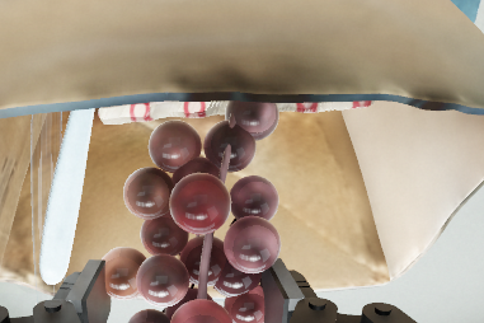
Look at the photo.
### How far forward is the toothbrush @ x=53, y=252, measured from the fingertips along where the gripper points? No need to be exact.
4 centimeters

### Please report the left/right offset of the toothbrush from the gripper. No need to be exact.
left by 6 centimeters

